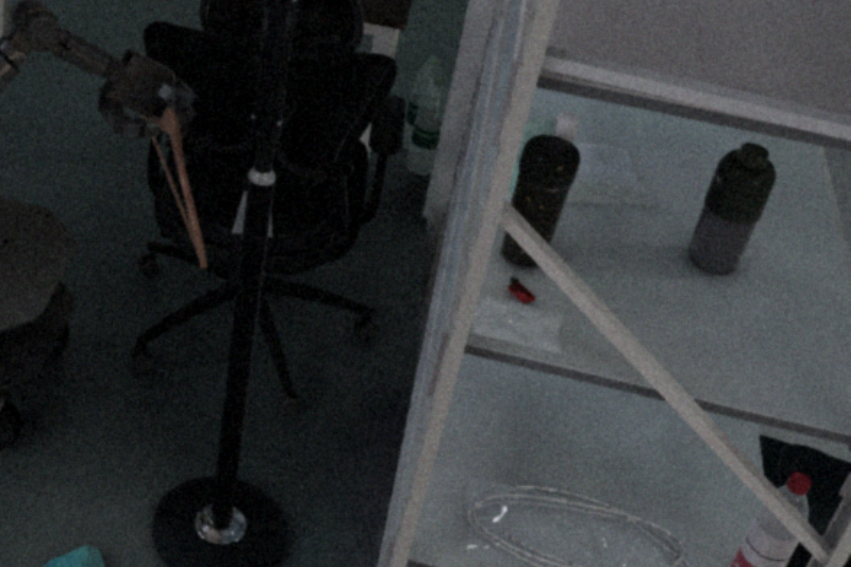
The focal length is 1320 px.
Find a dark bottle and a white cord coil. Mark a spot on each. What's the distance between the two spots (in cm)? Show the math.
Dark bottle: at (735, 181), depth ≈ 192.1 cm
White cord coil: at (632, 538), depth ≈ 207.5 cm
Gap in the image plane ≈ 56.8 cm
Depth gap = 207.5 − 192.1 = 15.4 cm
Straight-line distance = √(gap in the image plane² + depth gap²) = √(56.8² + 15.4²) = 58.9 cm
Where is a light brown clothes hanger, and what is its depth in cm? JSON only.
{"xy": [167, 122], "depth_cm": 231.3}
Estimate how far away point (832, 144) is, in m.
1.53
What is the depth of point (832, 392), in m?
1.82
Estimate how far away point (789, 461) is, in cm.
245.0
